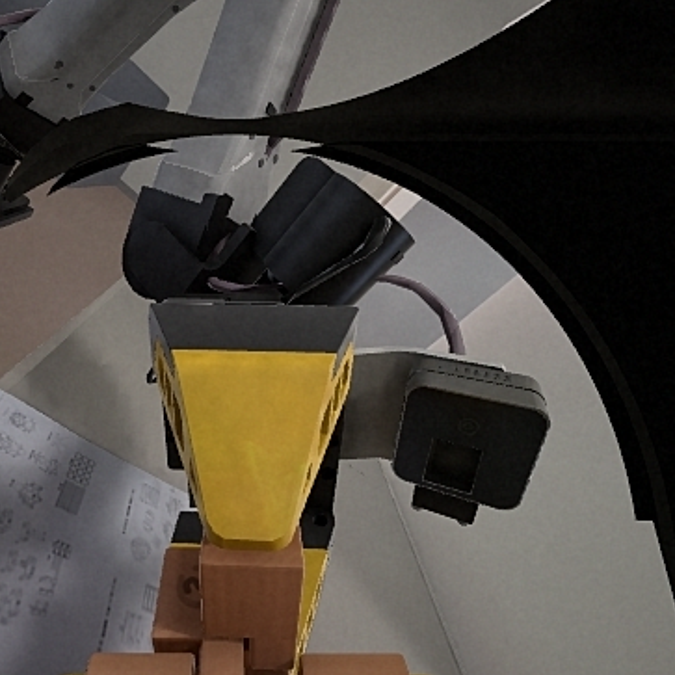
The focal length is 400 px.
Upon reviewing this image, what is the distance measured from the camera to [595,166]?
0.73 inches

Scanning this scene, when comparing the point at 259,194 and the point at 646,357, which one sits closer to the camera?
the point at 646,357

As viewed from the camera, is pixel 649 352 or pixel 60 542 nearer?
pixel 649 352

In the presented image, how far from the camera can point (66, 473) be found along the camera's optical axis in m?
0.243

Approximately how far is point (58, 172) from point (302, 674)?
0.094 metres

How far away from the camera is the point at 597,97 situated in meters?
0.018

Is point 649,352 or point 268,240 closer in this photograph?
point 649,352

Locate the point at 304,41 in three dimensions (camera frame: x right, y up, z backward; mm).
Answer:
(-28, 167, -240)

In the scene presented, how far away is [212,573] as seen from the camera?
0.065m

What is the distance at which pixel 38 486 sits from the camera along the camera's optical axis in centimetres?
21.9

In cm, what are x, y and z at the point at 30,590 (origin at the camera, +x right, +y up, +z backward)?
(-17.2, -14.1, -17.8)

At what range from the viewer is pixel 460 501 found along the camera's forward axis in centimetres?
16.4

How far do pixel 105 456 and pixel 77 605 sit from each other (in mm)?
114

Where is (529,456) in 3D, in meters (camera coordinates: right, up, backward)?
(0.053, -0.038, -0.146)

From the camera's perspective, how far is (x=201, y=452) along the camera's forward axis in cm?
7.2

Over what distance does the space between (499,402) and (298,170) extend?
15.4 centimetres

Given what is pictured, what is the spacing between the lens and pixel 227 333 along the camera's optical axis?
0.092m

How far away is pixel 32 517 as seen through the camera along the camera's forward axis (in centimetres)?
20.3

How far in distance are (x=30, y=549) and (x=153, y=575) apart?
0.087 m

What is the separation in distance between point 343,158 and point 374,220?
0.192m
